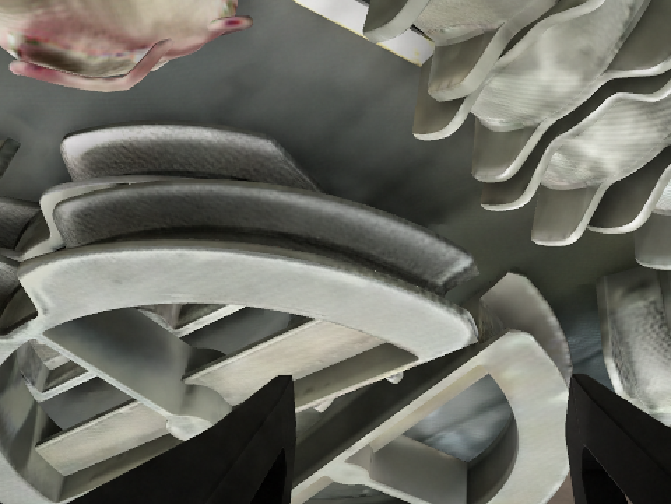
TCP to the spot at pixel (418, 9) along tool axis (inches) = 4.4
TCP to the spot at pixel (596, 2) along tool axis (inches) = 3.9
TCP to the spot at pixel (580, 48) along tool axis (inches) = 4.6
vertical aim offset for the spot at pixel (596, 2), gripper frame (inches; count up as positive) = 2.2
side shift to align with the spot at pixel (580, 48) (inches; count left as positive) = -1.8
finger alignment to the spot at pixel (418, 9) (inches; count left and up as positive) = 0.0, 2.0
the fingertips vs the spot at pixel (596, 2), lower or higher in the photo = lower
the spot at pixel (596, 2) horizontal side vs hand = right
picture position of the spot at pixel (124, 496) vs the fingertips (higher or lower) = lower
